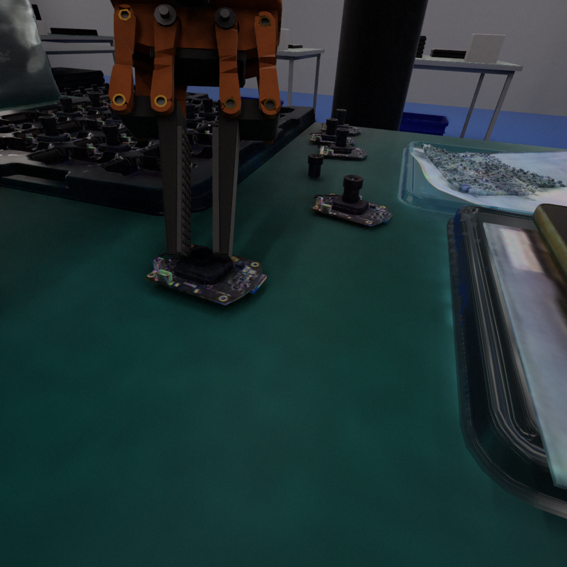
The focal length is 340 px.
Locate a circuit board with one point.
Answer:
(230, 274)

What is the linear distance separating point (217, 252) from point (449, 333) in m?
0.118

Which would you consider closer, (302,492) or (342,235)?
(302,492)

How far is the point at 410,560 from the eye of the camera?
0.294 ft

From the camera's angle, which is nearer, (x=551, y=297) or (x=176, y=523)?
(x=176, y=523)

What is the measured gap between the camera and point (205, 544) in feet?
0.298

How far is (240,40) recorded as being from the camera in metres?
0.168

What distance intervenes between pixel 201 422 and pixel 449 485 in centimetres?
8.3

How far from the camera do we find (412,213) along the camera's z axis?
271mm

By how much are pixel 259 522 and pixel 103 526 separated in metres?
0.043

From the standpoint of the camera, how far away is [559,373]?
12.3 cm

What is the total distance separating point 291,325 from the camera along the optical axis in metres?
0.160

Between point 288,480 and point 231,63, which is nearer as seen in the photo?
point 288,480

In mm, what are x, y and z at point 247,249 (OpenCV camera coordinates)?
(-23, -22, 215)

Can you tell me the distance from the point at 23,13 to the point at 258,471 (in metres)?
0.740

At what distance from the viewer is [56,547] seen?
3.49 inches

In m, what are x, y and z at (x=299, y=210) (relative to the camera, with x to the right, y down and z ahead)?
(0.013, -0.058, 0.266)

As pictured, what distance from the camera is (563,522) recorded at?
0.323 feet
